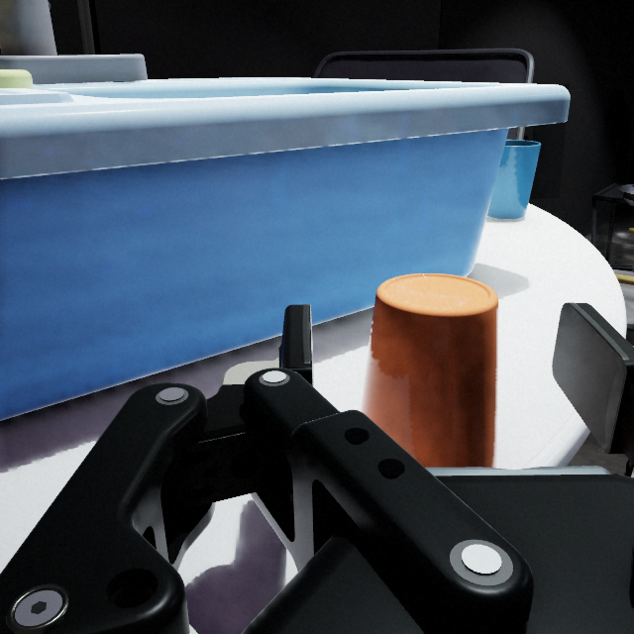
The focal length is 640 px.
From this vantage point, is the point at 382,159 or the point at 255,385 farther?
the point at 382,159

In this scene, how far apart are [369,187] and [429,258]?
0.190 feet

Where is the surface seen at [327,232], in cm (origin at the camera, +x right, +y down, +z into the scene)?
(0.4, -3.4, 26.0)

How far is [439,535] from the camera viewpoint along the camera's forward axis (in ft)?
0.249

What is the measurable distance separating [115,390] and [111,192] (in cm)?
7.2

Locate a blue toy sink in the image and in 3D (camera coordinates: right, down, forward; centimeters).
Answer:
(188,124), at (-3.8, -5.7, 18.9)

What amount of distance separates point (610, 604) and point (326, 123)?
17.9 centimetres

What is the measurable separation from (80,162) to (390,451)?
126mm

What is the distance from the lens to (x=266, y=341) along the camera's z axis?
10.51 inches

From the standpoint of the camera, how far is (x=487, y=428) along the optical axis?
0.162 m

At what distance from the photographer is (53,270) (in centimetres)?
19.5

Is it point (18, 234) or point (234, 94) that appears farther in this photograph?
point (234, 94)

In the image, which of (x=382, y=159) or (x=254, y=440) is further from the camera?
(x=382, y=159)

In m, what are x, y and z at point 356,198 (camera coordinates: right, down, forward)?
(0.016, -0.049, 0.263)

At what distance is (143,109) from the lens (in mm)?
181

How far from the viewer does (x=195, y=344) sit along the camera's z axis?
238mm

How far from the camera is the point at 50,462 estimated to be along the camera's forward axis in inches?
7.35

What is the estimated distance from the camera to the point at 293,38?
178.8 centimetres
